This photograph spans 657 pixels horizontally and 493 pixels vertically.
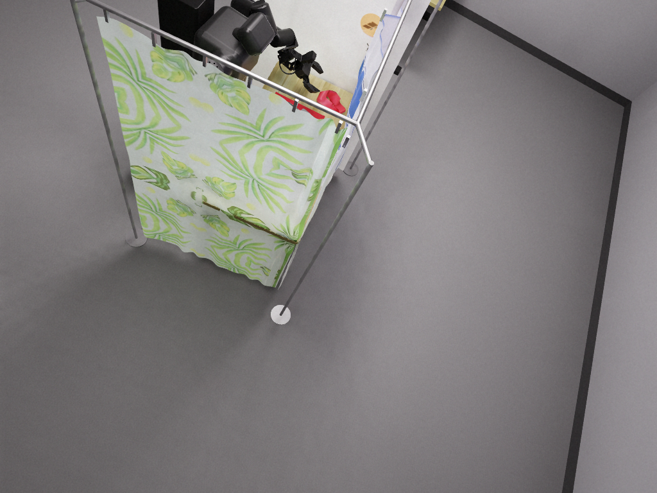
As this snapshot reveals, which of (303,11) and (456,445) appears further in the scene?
(456,445)

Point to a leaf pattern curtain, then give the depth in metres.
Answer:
(203, 151), 1.808 metres

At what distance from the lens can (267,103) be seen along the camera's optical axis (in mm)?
1469

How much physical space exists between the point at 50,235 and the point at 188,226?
34.34 inches

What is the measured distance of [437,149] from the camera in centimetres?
363.6

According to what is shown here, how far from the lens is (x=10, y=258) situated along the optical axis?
8.320 feet

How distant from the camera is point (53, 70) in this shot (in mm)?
3062

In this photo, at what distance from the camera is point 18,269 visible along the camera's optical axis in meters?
2.522

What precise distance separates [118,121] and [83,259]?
38.11 inches

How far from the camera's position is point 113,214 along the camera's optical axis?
277.8 centimetres

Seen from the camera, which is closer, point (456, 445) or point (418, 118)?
point (456, 445)

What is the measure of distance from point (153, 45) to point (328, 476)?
7.218 feet

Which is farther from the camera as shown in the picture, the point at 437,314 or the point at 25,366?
the point at 437,314

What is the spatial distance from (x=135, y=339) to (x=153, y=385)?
0.869ft

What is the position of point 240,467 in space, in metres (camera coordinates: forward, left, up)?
(2.413, 0.452, -1.141)

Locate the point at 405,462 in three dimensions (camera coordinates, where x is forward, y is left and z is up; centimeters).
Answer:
(263.2, -43.5, -121.6)

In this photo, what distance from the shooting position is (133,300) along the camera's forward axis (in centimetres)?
261.0

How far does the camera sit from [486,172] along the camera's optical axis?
3670 mm
